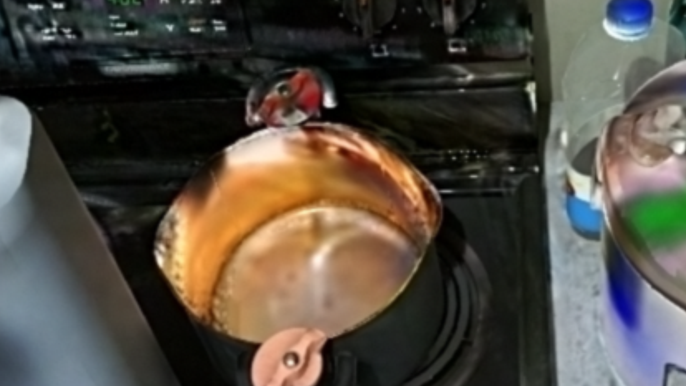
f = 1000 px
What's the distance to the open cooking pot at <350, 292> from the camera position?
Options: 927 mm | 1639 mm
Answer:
927 mm
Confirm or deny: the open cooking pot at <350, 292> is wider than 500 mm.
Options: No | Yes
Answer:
No
